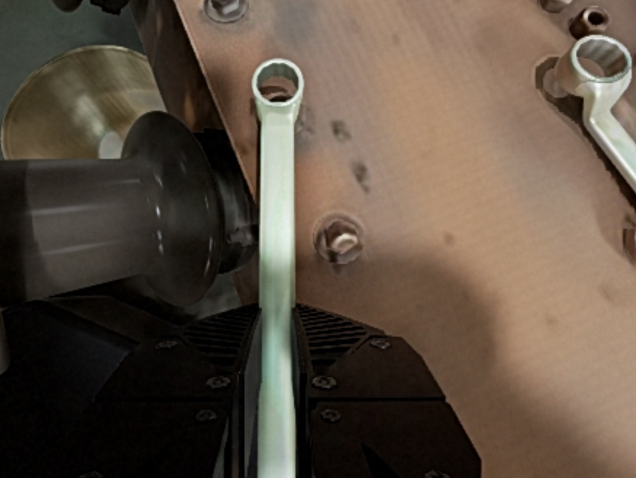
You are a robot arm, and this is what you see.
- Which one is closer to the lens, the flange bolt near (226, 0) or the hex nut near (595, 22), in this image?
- The flange bolt, I think.
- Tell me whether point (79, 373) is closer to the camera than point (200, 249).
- No
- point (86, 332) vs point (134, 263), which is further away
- Looks like point (86, 332).
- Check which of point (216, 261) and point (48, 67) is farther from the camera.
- Point (48, 67) is deeper.
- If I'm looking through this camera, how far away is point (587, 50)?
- It's about 172 millimetres away.
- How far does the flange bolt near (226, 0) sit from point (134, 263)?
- Roughly 148 millimetres.
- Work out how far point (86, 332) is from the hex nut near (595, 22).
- Somewhere around 630 millimetres.
